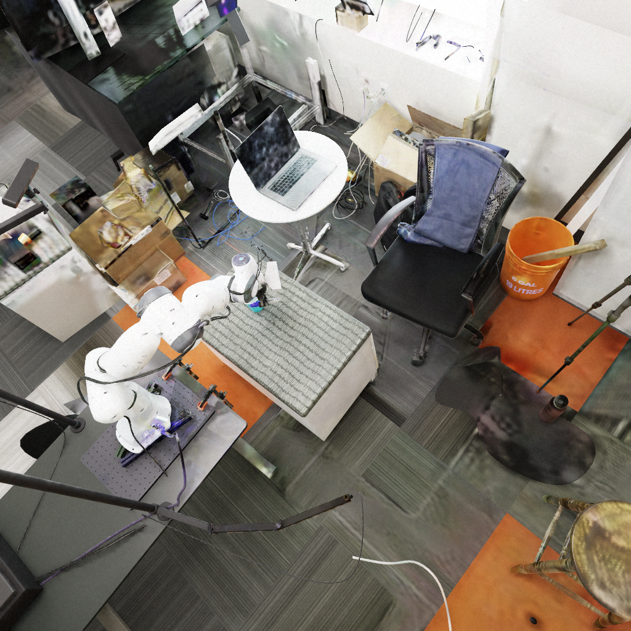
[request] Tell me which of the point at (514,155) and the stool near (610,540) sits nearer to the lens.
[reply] the stool near (610,540)
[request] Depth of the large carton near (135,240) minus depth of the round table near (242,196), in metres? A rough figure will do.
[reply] 0.5 m
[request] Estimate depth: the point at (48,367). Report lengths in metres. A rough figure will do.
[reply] 3.0 m
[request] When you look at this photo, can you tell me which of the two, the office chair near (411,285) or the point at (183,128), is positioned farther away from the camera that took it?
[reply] the point at (183,128)
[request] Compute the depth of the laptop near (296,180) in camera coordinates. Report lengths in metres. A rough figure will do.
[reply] 2.3 m
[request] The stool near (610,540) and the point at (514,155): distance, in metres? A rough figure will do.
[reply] 1.8 m
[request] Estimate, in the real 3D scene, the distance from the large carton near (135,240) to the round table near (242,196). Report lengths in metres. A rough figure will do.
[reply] 0.8 m
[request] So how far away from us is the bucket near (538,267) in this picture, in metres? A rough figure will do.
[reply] 2.3 m
